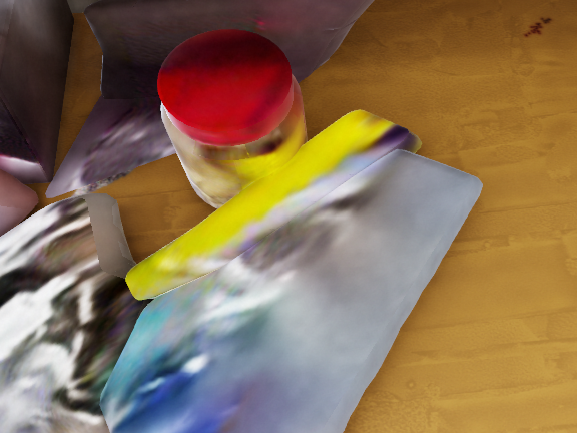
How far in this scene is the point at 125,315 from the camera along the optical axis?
562mm

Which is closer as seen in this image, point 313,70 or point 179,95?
point 179,95

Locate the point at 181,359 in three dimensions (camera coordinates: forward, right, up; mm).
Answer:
(536, -82, -110)

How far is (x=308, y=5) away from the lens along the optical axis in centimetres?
65.9

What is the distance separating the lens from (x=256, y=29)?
0.678 m

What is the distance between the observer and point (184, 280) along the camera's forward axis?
1.865ft

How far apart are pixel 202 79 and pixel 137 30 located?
132 mm

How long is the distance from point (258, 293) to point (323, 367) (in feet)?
0.260

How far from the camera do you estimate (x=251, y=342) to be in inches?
21.26

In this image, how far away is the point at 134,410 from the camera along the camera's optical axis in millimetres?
517

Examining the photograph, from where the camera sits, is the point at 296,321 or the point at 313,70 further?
the point at 313,70

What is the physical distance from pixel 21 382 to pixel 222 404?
16.5 cm

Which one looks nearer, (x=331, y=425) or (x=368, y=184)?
(x=331, y=425)

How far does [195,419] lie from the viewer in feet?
1.678

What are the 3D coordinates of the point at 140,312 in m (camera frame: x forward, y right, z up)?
(0.568, -0.121, -0.078)

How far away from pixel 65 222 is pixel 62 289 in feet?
0.213

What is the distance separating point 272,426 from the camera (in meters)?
0.507
